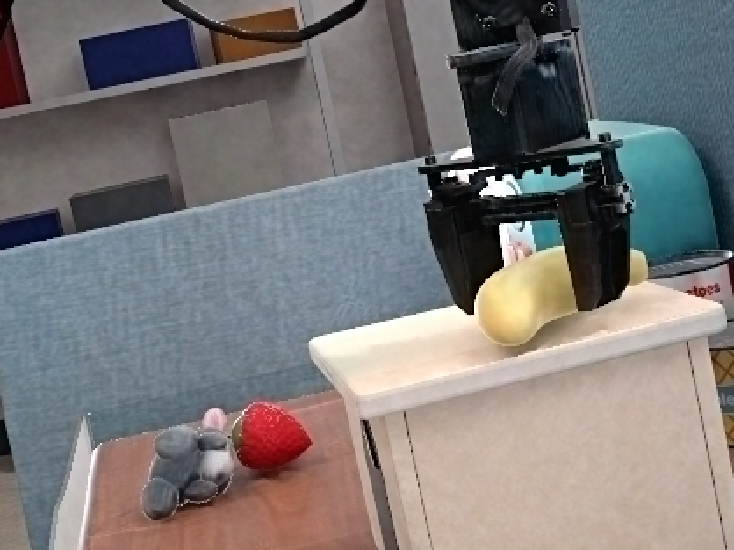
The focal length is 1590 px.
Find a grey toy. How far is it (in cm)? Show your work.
Pixel: (169, 484)
Endpoints: (168, 428), (201, 502)
Apparent size = √((201 - 168)² + (502 - 428)²) = 81 px
Physical size ≈ 4.5 cm
Depth = focal length · physical size / apparent size = 1590 · 4.5 / 81 = 88.3 cm
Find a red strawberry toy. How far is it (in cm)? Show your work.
Pixel: (264, 441)
Endpoints: (246, 407), (284, 464)
Apparent size = √((284 - 246)² + (464 - 407)²) = 69 px
Physical size ≈ 3.9 cm
Depth = focal length · physical size / apparent size = 1590 · 3.9 / 69 = 89.9 cm
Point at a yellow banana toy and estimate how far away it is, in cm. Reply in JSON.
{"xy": [543, 276], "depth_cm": 63.4}
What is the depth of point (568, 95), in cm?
64.8
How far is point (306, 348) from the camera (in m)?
1.17
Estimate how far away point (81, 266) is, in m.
1.17
